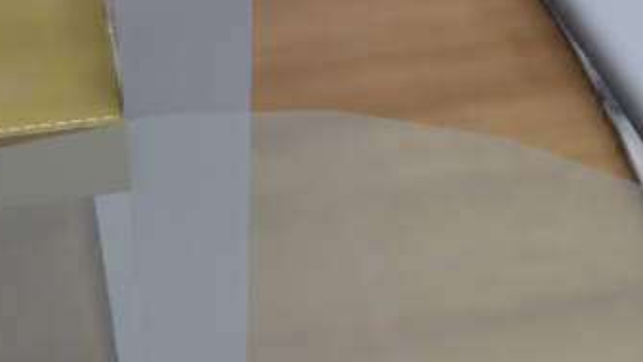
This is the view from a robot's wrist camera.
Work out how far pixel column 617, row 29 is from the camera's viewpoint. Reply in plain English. Close to 382 millimetres.
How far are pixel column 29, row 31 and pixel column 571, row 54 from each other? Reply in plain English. My estimate is 281 millimetres.
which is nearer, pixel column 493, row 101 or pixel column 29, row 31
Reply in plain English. The nearer one is pixel column 29, row 31.
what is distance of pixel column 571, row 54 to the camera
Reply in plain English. 396 millimetres, roughly.
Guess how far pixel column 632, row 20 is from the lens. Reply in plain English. It's 386 millimetres away.
